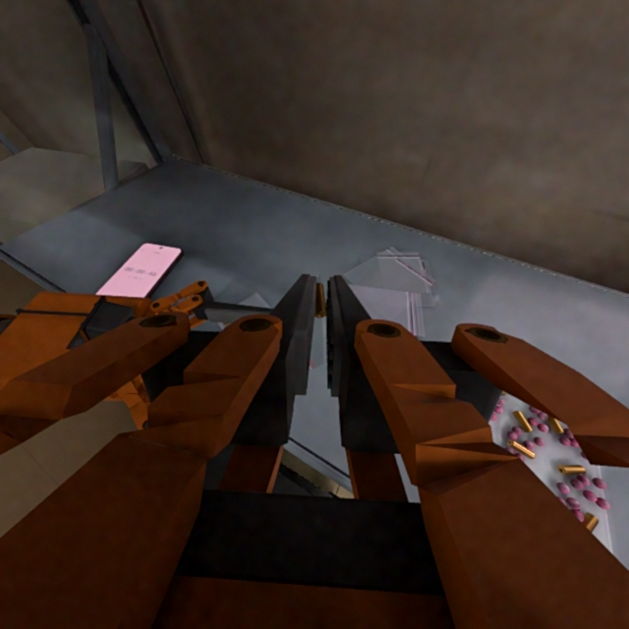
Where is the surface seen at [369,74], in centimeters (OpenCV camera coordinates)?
(10.3, -45.3, 40.1)

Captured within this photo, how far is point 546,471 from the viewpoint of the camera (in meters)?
0.198

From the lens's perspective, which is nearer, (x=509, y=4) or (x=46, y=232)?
(x=509, y=4)

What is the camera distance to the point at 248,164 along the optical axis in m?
0.683

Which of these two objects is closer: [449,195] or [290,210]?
[290,210]

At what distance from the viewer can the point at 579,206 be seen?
15.76 inches

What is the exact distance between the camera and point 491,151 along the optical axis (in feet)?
1.315

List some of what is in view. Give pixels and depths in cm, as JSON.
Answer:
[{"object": "phone", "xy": [142, 279], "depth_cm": 31.5}, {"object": "empty clear zip bag", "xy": [414, 276], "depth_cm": 32.1}]

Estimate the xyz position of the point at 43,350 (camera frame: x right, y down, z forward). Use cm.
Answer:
(-19.6, 2.6, 15.4)

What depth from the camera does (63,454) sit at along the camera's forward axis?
0.751 meters

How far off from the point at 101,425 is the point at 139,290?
0.865 metres

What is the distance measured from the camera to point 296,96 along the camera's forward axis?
483mm

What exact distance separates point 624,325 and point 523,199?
290 mm

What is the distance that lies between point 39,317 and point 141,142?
1.076m

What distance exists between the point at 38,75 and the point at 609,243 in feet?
6.216

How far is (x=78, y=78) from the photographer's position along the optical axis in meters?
0.752

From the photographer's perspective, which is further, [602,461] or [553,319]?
[553,319]

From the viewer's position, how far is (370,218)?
0.403 m
